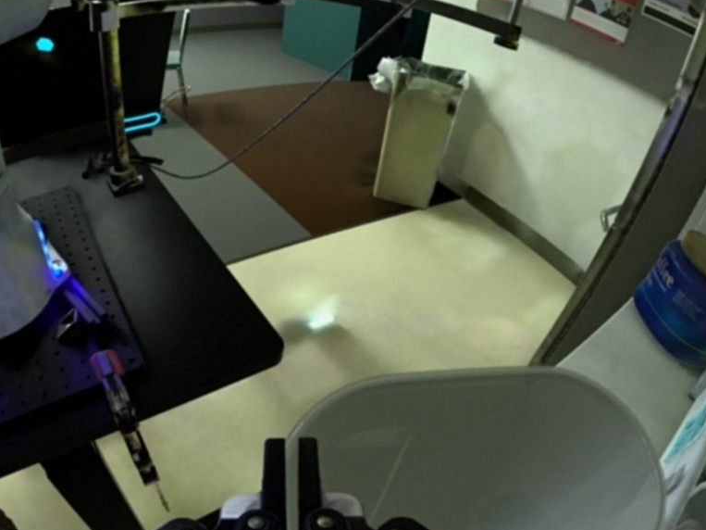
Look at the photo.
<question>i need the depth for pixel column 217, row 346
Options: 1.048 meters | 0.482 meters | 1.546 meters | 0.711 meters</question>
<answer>0.482 meters</answer>
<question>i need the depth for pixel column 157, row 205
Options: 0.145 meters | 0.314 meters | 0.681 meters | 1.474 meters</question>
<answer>0.681 meters</answer>
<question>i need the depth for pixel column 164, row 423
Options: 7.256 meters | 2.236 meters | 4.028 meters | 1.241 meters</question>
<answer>1.241 meters</answer>
